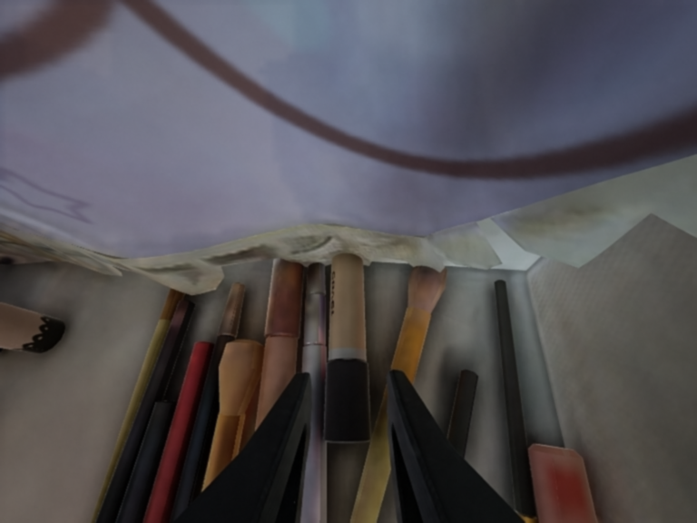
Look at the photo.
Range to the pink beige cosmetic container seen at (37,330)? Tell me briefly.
138 millimetres or so.
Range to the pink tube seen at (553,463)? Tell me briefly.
94 millimetres or so.
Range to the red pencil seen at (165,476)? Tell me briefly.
106 millimetres or so.
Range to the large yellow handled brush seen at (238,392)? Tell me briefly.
114 millimetres or so.
